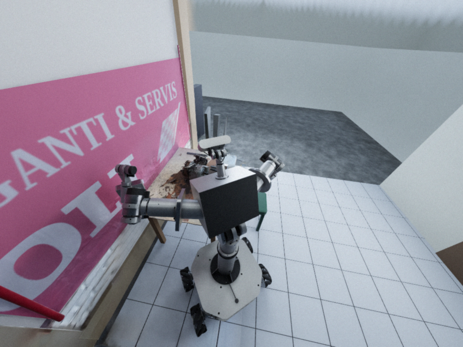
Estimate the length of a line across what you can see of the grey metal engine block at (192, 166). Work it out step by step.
Real span ≈ 24.7 cm
Endpoints: (186, 177), (200, 155)
Span in pixels = sqrt((200 - 186)^2 + (177 - 155)^2) = 26 px
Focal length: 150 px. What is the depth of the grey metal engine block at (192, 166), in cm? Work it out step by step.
Distance from the camera = focal length * real span / span in pixels = 150 * 24.7 / 26 = 142.5 cm
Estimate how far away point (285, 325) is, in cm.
126.3
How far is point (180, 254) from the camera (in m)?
1.617
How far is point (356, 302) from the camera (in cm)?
141.7
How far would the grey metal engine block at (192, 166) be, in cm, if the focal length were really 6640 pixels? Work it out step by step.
Distance from the camera = focal length * real span / span in pixels = 6640 * 24.7 / 26 = 6308.0 cm
